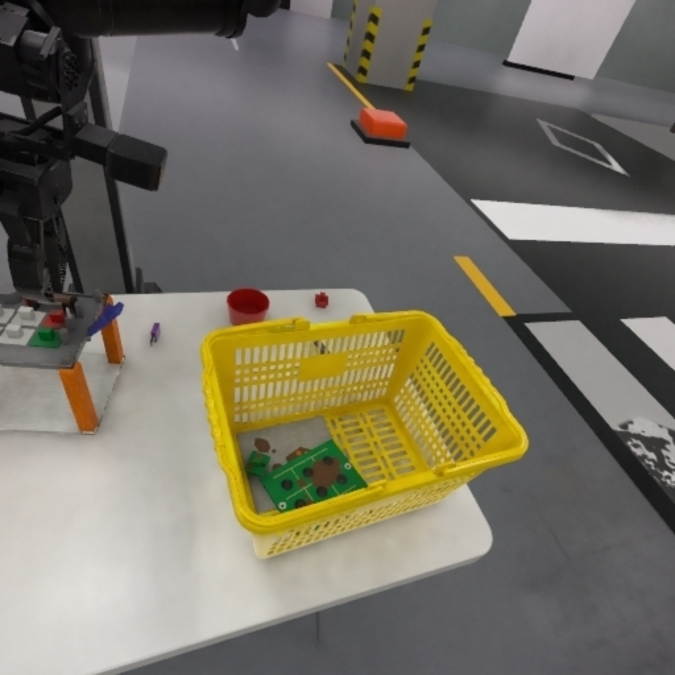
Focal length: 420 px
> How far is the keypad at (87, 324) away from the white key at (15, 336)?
About 79 millimetres apart.
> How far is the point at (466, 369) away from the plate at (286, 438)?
About 284 millimetres apart.
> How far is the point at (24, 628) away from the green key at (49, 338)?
About 313 millimetres apart.
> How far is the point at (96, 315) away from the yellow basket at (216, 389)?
About 237 millimetres apart.
